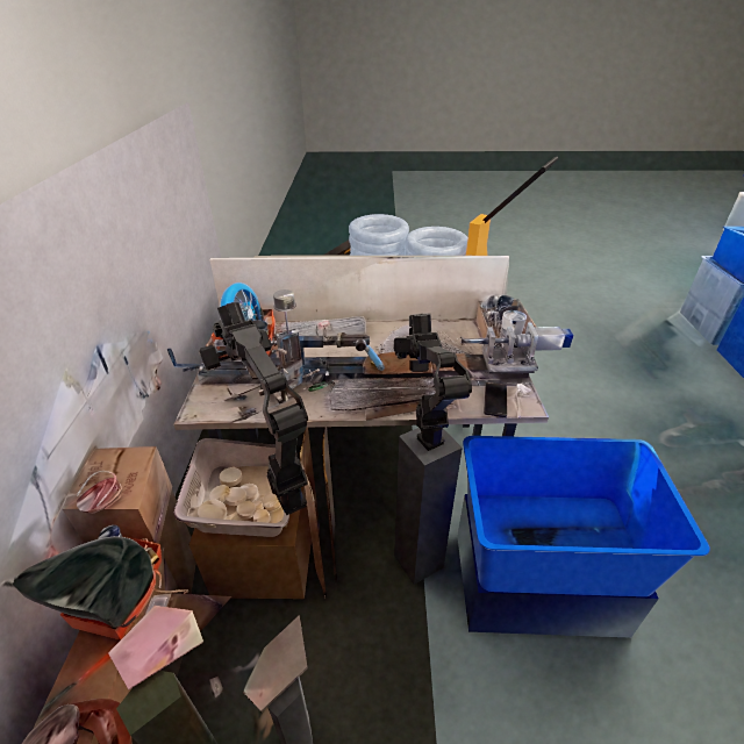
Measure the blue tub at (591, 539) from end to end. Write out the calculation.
True size: about 65.2 cm
Opposite edges: (469, 514), (693, 519)
Size in the image = sqrt((693 - 469)^2 + (519 - 514)^2) = 224 px
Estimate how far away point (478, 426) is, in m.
2.383
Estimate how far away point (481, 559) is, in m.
1.452
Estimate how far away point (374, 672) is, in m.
1.605
